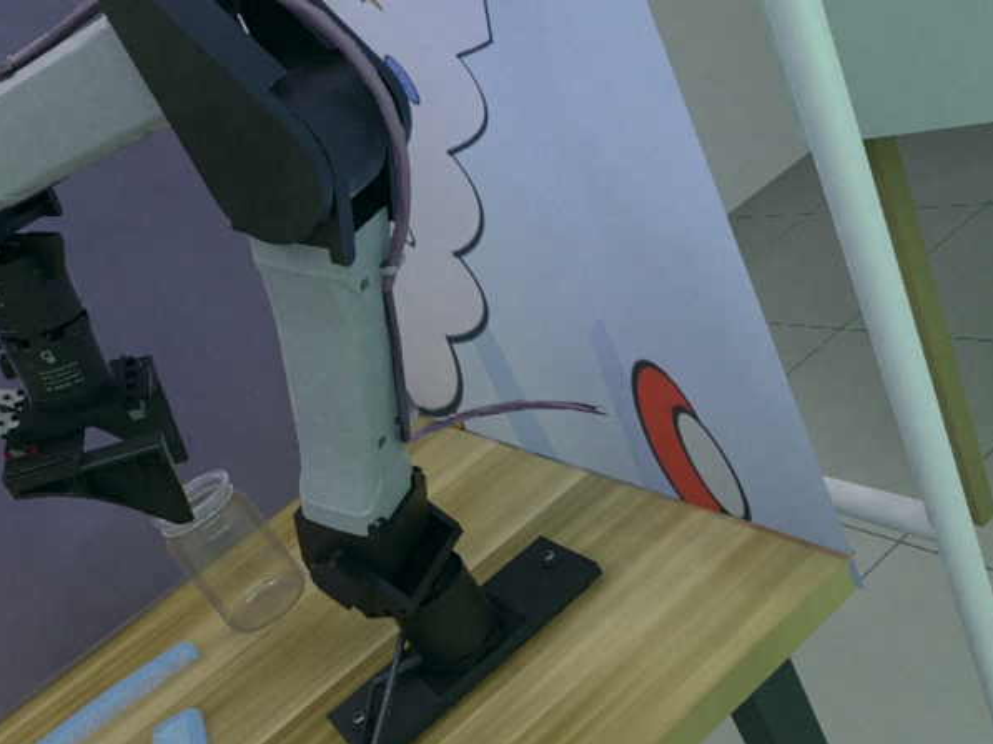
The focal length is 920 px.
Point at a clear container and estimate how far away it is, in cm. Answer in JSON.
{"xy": [256, 576], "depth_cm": 80.6}
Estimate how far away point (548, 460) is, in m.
0.833
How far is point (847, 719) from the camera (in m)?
1.360
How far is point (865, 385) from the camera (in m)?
2.033
